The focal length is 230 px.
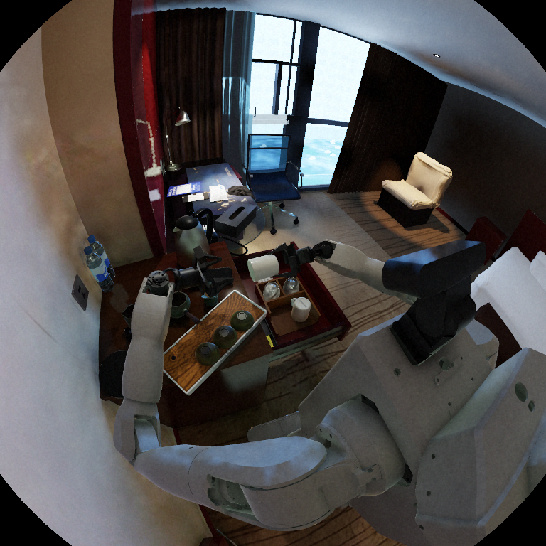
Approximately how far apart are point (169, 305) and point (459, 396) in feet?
2.081

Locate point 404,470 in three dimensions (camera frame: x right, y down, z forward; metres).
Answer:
(0.162, 0.244, 0.181)

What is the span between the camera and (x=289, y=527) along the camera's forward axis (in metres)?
0.151

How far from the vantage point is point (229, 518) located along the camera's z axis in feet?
2.588

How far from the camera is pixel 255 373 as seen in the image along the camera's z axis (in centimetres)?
82.0

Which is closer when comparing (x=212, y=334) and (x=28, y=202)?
(x=28, y=202)

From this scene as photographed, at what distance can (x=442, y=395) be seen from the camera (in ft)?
0.632

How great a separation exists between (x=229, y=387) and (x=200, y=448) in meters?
0.577

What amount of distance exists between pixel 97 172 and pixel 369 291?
7.187 ft

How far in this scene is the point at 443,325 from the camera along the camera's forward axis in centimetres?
19.2

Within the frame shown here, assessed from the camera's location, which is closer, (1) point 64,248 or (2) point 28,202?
(2) point 28,202

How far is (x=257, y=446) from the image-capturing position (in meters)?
0.263

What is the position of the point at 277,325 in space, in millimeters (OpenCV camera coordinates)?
(20, 229, 993)

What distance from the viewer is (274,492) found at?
17.0cm

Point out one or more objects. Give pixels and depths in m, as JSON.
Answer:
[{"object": "grey tissue box", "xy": [234, 215], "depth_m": 1.367}, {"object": "wooden tea tray", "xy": [187, 376], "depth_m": 0.611}, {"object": "green tea cup", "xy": [229, 338], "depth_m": 0.688}, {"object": "water bottle", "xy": [98, 274], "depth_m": 0.734}, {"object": "office chair", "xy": [272, 189], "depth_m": 2.404}, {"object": "steel electric kettle", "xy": [185, 235], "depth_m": 0.823}]

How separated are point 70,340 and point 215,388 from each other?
54.5cm

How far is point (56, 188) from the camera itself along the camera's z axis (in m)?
0.497
